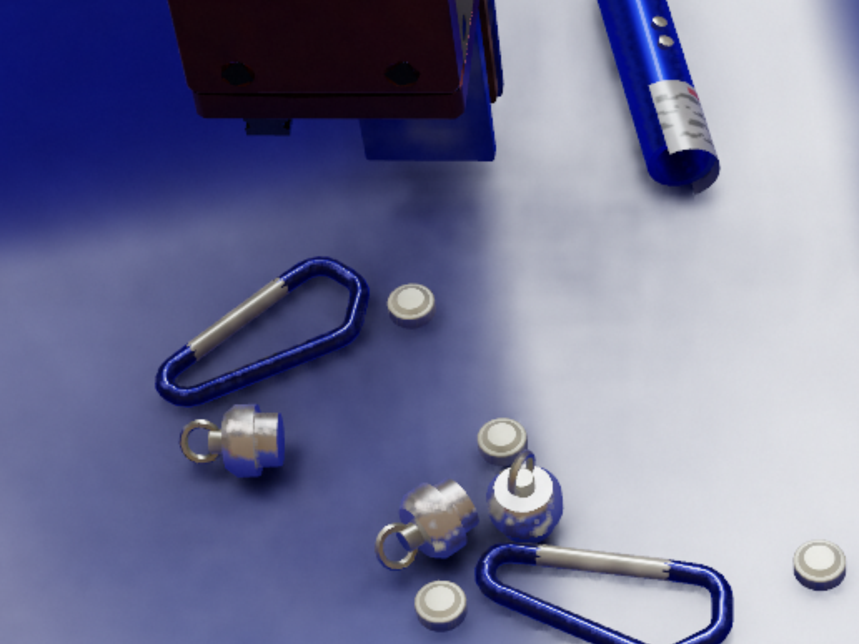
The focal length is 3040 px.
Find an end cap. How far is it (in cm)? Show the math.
Position in the image: (535, 491)
Endpoints: (497, 529), (554, 475)
Apparent size = √((554 - 497)² + (529 - 475)²) = 79 px
Real size ≈ 1.4 cm
Distance from the camera = focal length × real size / apparent size = 3040 × 1.4 / 79 = 53.9 cm
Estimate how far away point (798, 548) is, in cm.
52.1
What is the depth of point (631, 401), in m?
0.551
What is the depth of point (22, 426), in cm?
57.0
